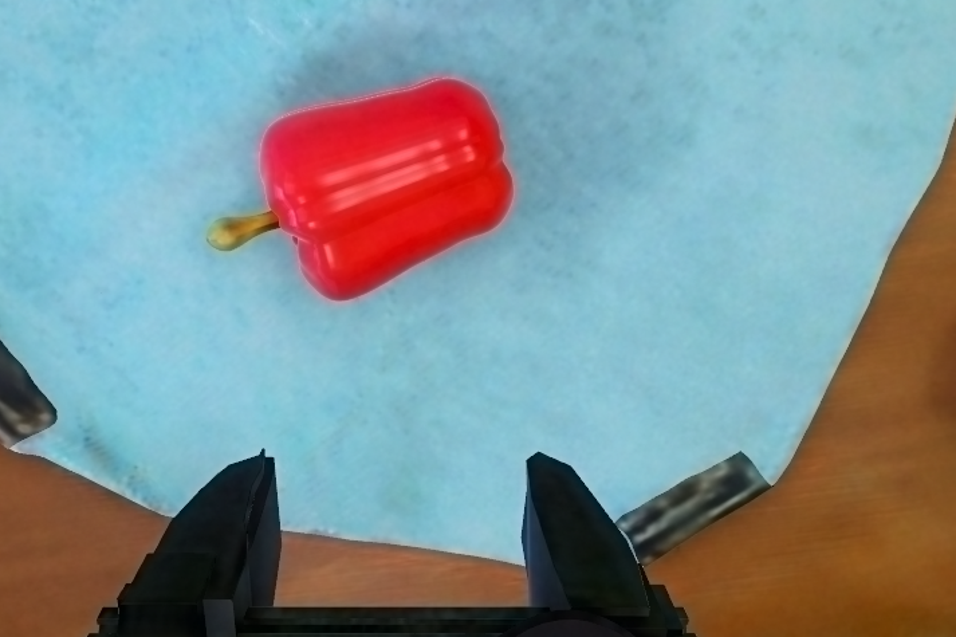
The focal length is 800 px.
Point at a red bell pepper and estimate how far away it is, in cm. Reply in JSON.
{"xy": [374, 170], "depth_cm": 17.9}
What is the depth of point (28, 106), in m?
0.216
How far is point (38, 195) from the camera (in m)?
0.224
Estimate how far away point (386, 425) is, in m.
0.251
